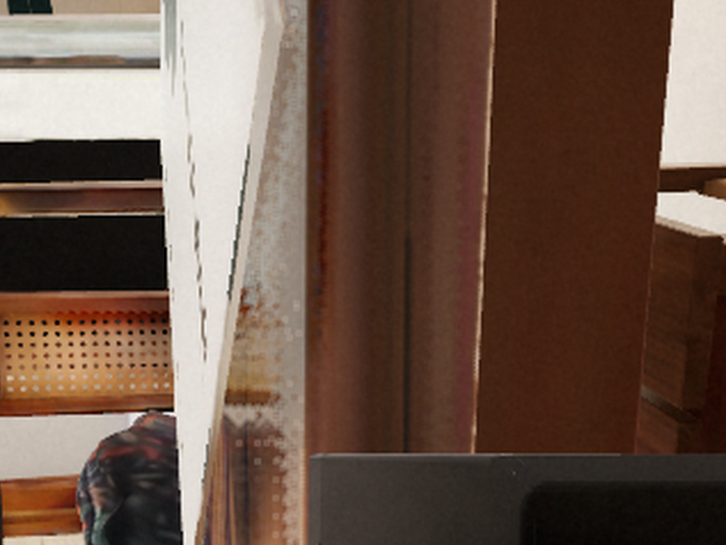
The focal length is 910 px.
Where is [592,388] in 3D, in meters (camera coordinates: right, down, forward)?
(0.074, 0.038, 0.312)

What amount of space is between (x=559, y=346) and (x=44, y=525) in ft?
3.075

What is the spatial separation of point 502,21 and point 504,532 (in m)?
0.254

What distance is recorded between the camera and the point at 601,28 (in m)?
0.286

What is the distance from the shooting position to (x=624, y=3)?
286 millimetres

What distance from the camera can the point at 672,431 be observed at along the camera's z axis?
718 millimetres

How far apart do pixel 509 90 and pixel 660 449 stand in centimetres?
52.1

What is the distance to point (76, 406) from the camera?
3.377 feet

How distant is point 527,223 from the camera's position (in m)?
0.294

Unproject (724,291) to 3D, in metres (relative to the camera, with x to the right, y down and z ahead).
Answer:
(0.266, 0.014, 0.722)

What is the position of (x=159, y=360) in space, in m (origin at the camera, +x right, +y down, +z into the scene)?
(-0.238, 0.103, 1.042)

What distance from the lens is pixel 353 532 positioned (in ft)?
0.260

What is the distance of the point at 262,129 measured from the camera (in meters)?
0.128

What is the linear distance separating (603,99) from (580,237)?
43 millimetres

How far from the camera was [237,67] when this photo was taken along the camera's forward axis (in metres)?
0.133

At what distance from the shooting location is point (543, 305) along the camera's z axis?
0.301 meters

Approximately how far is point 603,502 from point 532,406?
274 millimetres
